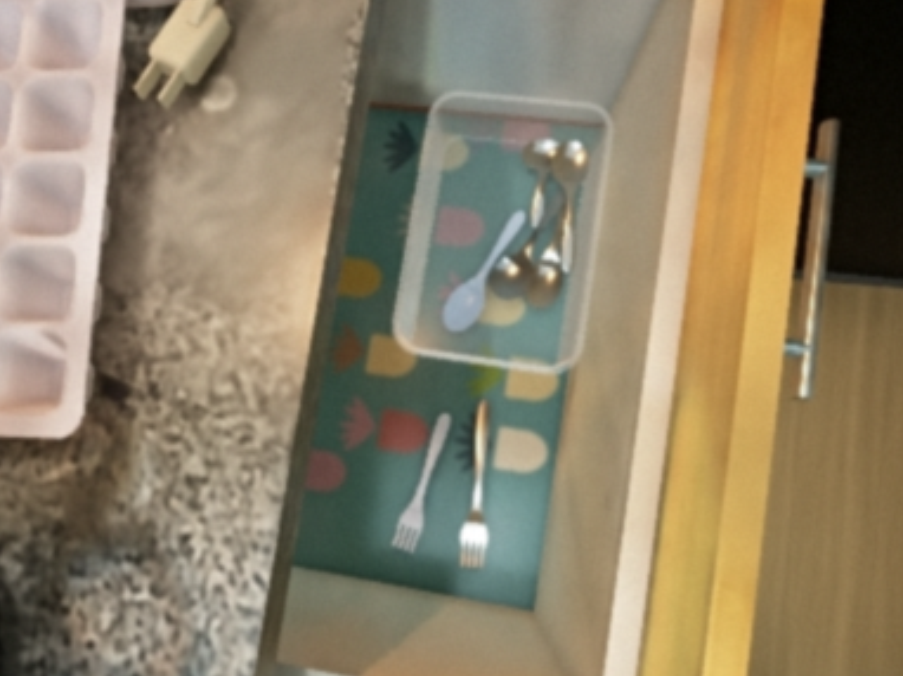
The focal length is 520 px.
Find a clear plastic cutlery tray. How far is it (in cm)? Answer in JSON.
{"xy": [447, 206], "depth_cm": 57.9}
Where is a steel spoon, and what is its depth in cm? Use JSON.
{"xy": [547, 289], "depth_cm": 55.8}
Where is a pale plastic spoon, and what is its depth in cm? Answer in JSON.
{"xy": [471, 296], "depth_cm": 56.4}
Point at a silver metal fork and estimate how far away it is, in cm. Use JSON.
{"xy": [476, 530], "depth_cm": 54.6}
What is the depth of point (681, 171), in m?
0.33
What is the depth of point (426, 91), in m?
0.57
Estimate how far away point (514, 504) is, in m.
0.55
